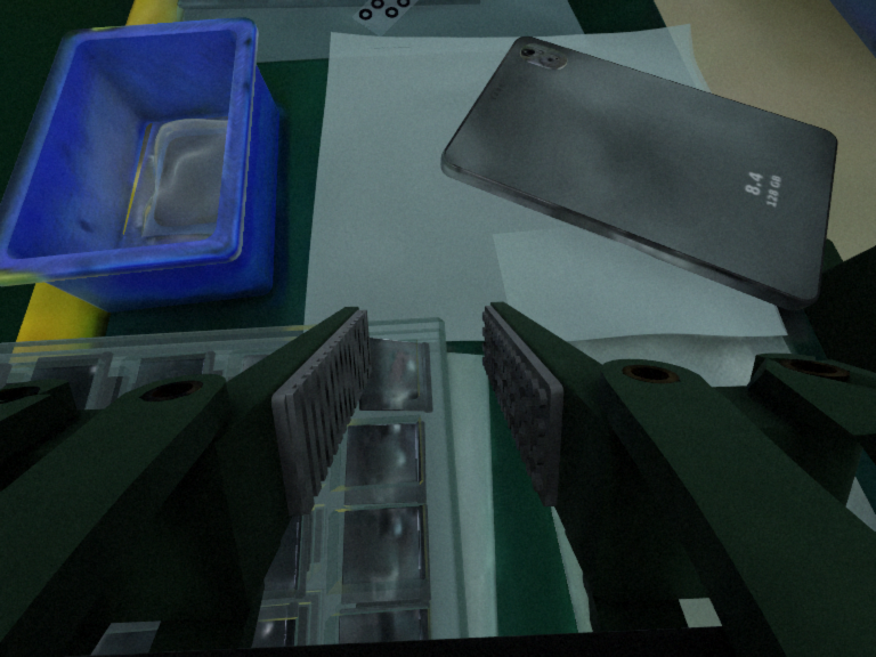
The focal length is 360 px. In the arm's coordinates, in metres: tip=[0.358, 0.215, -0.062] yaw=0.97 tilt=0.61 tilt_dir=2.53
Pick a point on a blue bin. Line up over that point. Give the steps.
Blue bin: pixel (98, 110)
Spot straight below the gripper: (426, 352)
Offset right in the image ≈ -0.174 m
Offset up in the image ≈ 0.148 m
Image right, in the arm's axes = (cos(yaw), sin(yaw)) = (cos(0.97), sin(0.97)) = (0.565, 0.825)
Image up, in the arm's axes = (-sin(yaw), cos(yaw)) = (-0.825, 0.565)
Move = offset right · image right + offset up · image up = -0.174 · (0.565, 0.825) + 0.148 · (-0.825, 0.565) = (-0.220, -0.060) m
New position = tip + move = (0.358, 0.215) + (-0.220, -0.060) = (0.138, 0.155) m
Distance to move = √((-0.220)² + (-0.060)²) = 0.228 m
Lined up to begin with (within 0.02 m)? 0.228 ≥ 0.02, so no
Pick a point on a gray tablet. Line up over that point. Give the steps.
Gray tablet: pixel (666, 145)
Spot straight below the gripper: (426, 352)
Offset right in the image ≈ 0.142 m
Offset up in the image ≈ 0.127 m
Image right, in the arm's axes = (cos(yaw), sin(yaw)) = (cos(0.97), sin(0.97)) = (0.565, 0.825)
Image up, in the arm's axes = (-sin(yaw), cos(yaw)) = (-0.825, 0.565)
Move = offset right · image right + offset up · image up = 0.142 · (0.565, 0.825) + 0.127 · (-0.825, 0.565) = (-0.025, 0.189) m
New position = tip + move = (0.358, 0.215) + (-0.025, 0.189) = (0.333, 0.404) m
Distance to move = √((-0.025)² + 0.189²) = 0.191 m
Lined up to begin with (within 0.02 m)? 0.191 ≥ 0.02, so no
